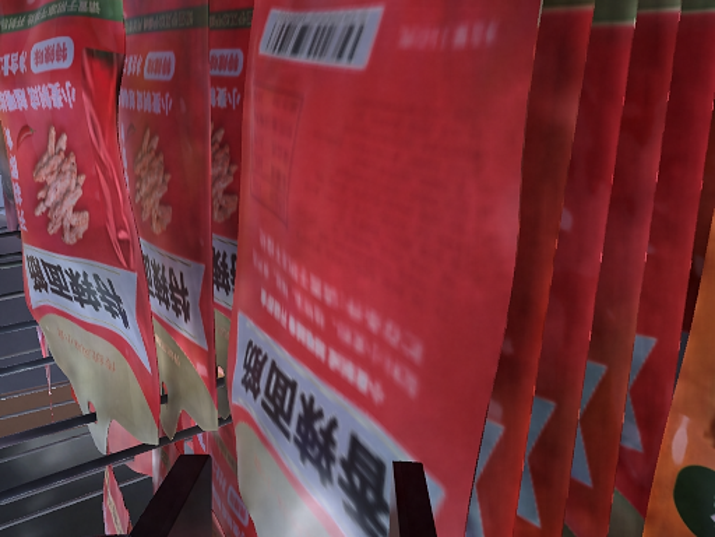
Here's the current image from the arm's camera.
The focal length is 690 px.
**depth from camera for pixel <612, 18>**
0.187 meters

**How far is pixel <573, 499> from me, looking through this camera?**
0.254 meters

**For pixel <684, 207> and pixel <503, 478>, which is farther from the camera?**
pixel <684, 207>

